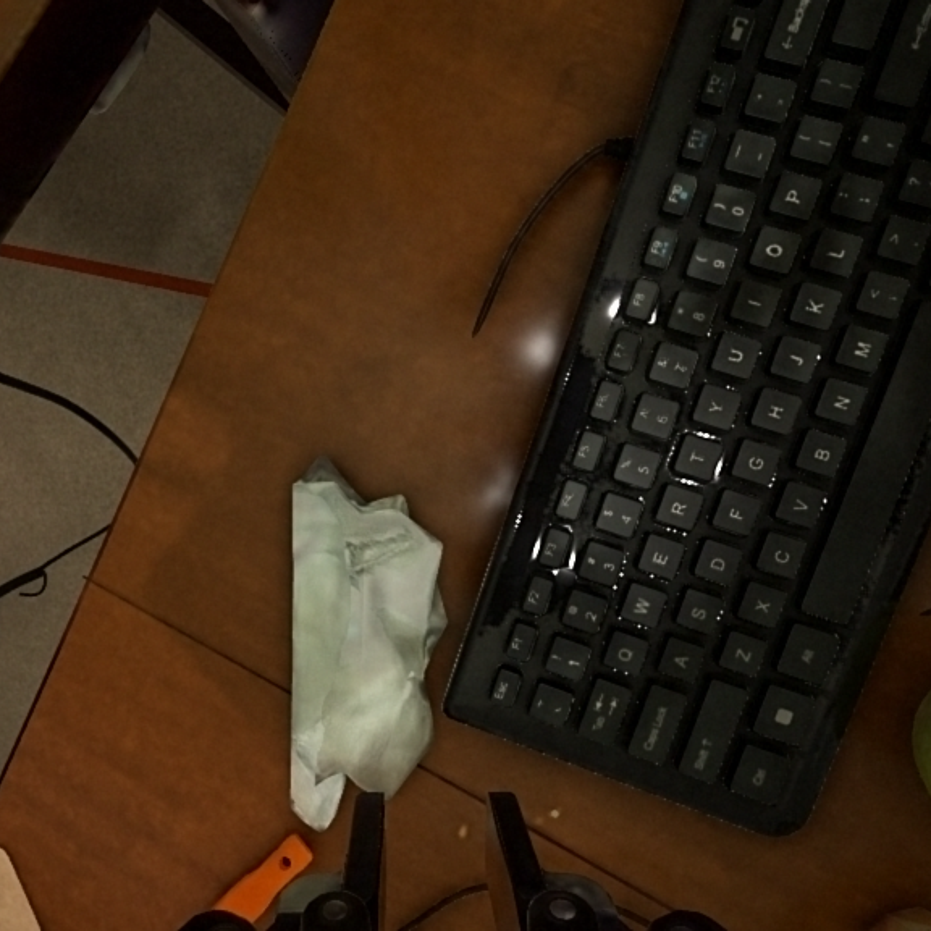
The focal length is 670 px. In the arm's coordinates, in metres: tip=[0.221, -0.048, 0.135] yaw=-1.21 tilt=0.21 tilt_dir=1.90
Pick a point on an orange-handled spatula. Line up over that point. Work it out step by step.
Orange-handled spatula: at (269, 878)
Where the gripper would land: (476, 679)
Offset right in the image: about -0.093 m
Offset up in the image: about -0.103 m
Image right, in the arm's axes = (cos(yaw), sin(yaw)) = (cos(-1.21), sin(-1.21)) = (0.353, -0.936)
Image up, in the arm's axes = (-sin(yaw), cos(yaw)) = (0.936, 0.353)
Move = offset right * image right + offset up * image up = -0.093 * (0.353, -0.936) + (-0.103) * (0.936, 0.353) = (-0.129, 0.051) m
New position = tip + move = (0.221, -0.048) + (-0.129, 0.051) = (0.092, 0.003) m
Distance to move = sqrt((-0.129)^2 + 0.051^2) = 0.139 m
Lined up before the move (within 0.02 m)? 0.139 >= 0.02, so no
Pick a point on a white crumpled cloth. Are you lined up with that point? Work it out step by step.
White crumpled cloth: at (359, 686)
Where the gripper would land: (476, 679)
Offset right in the image: about -0.052 m
Offset up in the image: about -0.013 m
Image right, in the arm's axes = (cos(yaw), sin(yaw)) = (cos(-1.21), sin(-1.21)) = (0.353, -0.936)
Image up, in the arm's axes = (-sin(yaw), cos(yaw)) = (0.936, 0.353)
Move = offset right * image right + offset up * image up = -0.052 * (0.353, -0.936) + (-0.013) * (0.936, 0.353) = (-0.031, 0.044) m
New position = tip + move = (0.221, -0.048) + (-0.031, 0.044) = (0.190, -0.004) m
Distance to move = sqrt((-0.031)^2 + 0.044^2) = 0.054 m
Lined up (within 0.02 m)? 0.054 >= 0.02, so no
